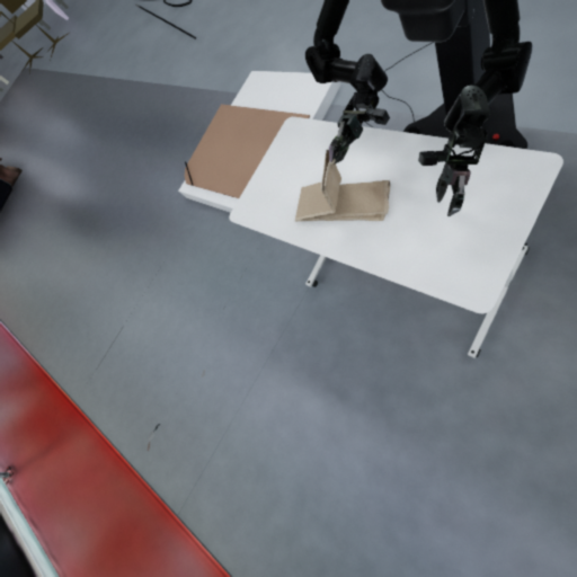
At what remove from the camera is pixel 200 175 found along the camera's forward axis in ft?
10.322

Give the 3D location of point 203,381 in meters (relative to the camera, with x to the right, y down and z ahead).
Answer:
(-0.550, 0.601, 2.588)

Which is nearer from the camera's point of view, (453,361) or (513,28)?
(513,28)

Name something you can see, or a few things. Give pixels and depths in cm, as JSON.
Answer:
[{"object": "white box", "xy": [316, 98], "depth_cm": 290.3}, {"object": "long brown towel strip", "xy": [322, 207], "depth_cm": 160.9}]

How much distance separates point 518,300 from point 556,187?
63.4cm

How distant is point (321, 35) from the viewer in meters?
1.498

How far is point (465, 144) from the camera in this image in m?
1.182

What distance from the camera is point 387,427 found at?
1992 mm

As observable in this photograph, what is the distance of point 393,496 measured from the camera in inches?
73.70

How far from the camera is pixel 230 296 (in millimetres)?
2738

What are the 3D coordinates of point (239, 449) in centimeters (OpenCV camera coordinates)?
(-28.2, 92.4, 230.6)

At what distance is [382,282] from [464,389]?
27.80 inches

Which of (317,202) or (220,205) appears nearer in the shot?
(317,202)

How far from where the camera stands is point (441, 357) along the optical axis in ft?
6.549

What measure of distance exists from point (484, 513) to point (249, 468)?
3.864 feet

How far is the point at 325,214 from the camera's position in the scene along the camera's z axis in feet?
5.234

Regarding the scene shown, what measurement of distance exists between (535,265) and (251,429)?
1733 mm

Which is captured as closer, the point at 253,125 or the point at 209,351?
the point at 209,351
